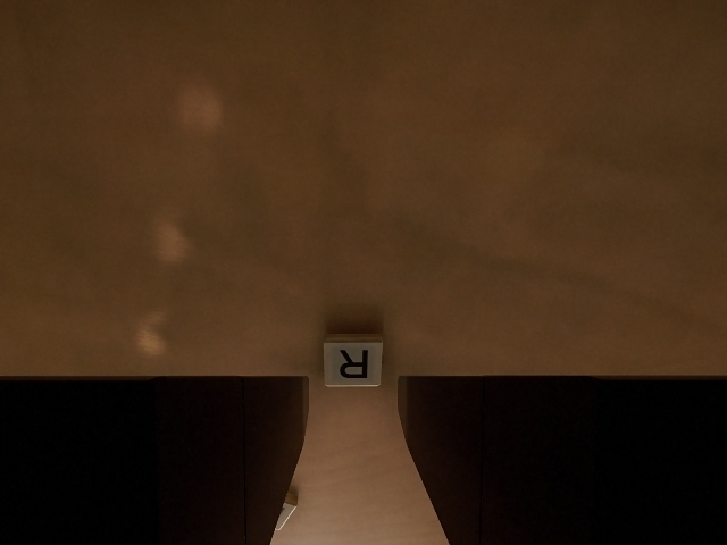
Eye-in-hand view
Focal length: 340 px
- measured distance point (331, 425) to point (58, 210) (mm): 108
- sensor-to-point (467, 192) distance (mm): 95
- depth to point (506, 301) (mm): 109
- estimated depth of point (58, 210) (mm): 90
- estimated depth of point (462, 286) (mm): 106
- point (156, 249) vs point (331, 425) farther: point (331, 425)
